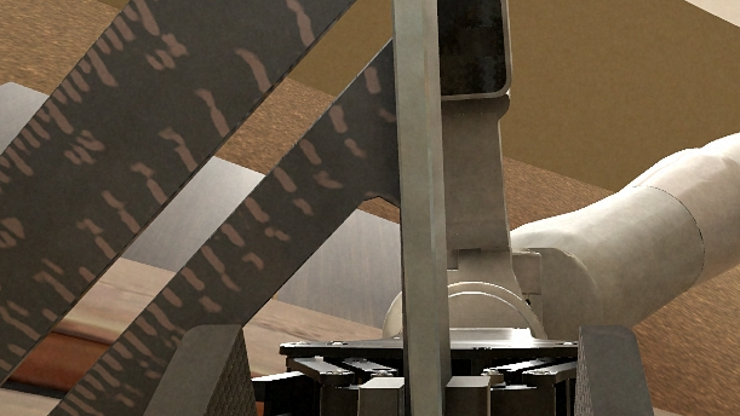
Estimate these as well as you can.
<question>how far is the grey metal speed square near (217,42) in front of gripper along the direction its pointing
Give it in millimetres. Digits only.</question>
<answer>46</answer>
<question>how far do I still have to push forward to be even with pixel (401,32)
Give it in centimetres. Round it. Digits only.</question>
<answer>4</answer>
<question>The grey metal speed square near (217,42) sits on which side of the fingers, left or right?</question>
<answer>left</answer>
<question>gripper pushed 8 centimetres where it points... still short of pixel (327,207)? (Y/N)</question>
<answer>N</answer>
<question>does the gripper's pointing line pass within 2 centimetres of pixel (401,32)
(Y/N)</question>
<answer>N</answer>
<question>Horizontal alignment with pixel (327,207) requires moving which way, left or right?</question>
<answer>left</answer>
